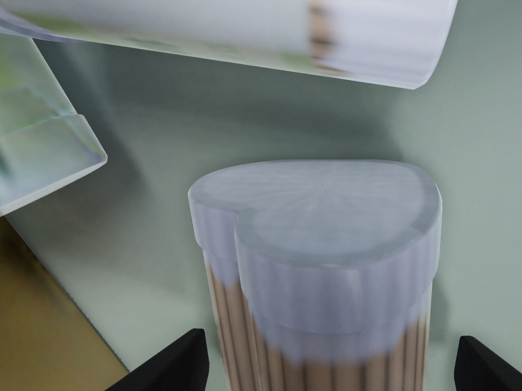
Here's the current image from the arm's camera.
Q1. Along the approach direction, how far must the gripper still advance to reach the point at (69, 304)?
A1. 21 mm

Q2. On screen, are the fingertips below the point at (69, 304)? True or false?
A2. True

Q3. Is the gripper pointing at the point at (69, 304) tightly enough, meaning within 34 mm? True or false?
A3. False

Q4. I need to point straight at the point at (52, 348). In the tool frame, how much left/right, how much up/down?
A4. Left 83 mm, down 11 mm

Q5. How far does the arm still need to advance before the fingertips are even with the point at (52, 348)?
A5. 8 mm

